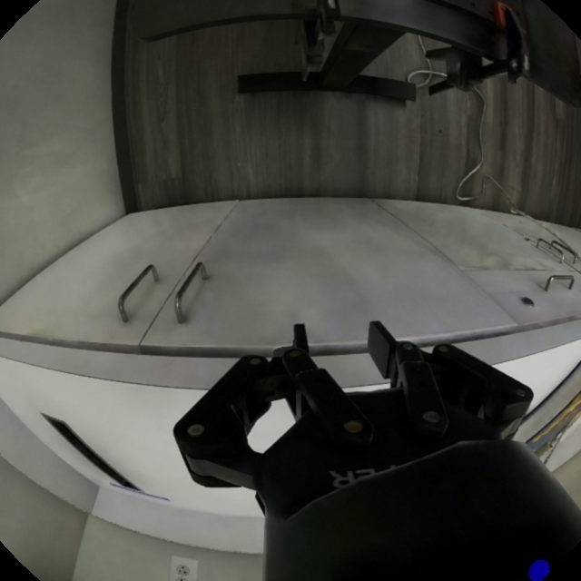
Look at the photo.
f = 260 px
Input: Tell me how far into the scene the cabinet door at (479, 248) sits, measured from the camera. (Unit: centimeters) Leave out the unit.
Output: 46.7
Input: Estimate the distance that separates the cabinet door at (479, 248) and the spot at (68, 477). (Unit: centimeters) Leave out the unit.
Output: 115.3
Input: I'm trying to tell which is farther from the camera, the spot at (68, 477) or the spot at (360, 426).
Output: spot at (68, 477)
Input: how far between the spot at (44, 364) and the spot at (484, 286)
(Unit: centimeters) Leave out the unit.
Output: 60.4
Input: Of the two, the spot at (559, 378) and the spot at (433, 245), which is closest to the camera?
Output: spot at (559, 378)
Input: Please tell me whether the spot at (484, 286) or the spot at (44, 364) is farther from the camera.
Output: spot at (484, 286)
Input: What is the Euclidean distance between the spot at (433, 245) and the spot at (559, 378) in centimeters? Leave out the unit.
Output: 34.8
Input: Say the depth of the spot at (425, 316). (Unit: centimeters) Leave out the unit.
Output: 27.2
